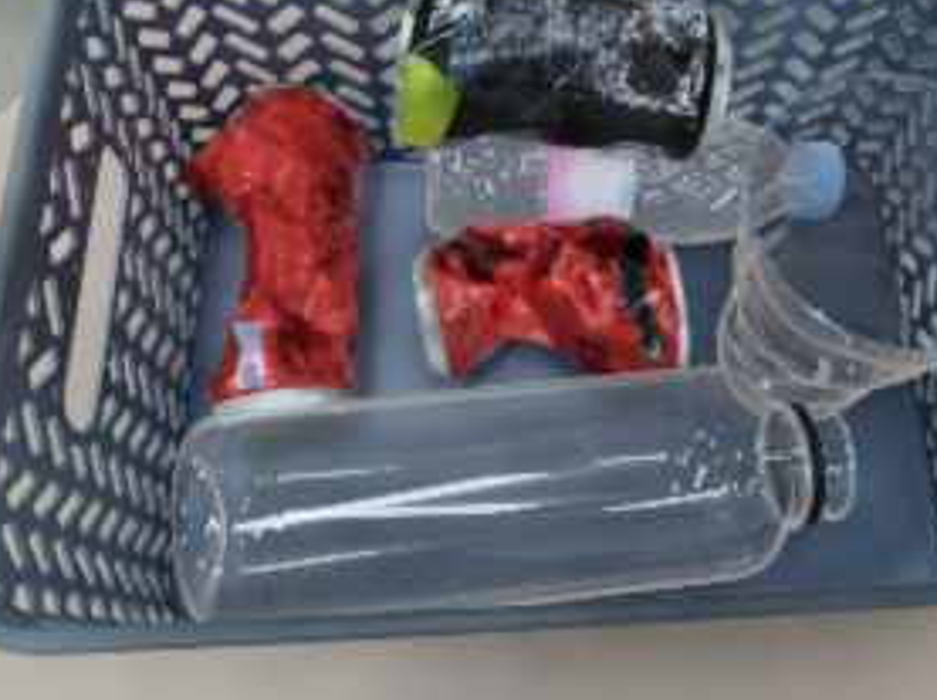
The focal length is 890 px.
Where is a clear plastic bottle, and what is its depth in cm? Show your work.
Position in the image: (482, 539)
Edges: (172, 527), (855, 462)
Apparent size = sqrt((855 - 172)^2 + (527 - 462)^2) = 686 px
Real size: about 21.2 cm
Depth = focal length * real size / apparent size = 890 * 21.2 / 686 = 27.5 cm
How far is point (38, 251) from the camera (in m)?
0.238
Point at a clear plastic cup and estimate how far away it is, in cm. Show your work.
Position in the image: (891, 167)
Edges: (877, 388), (928, 81)
Apparent size = sqrt((928 - 877)^2 + (388 - 81)^2) = 311 px
Real size: about 9.6 cm
Depth = focal length * real size / apparent size = 890 * 9.6 / 311 = 27.5 cm
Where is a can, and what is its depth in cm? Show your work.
Position in the image: (539, 59)
Edges: (399, 52), (730, 70)
Apparent size = sqrt((730 - 399)^2 + (70 - 52)^2) = 331 px
Real size: about 10.6 cm
Depth = focal length * real size / apparent size = 890 * 10.6 / 331 = 28.5 cm
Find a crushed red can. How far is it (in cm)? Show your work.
Position in the image: (624, 322)
Edges: (416, 307), (682, 292)
Apparent size = sqrt((682 - 416)^2 + (307 - 292)^2) = 266 px
Real size: about 9.4 cm
Depth = focal length * real size / apparent size = 890 * 9.4 / 266 = 31.5 cm
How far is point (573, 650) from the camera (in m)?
0.323
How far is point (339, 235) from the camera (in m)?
0.328
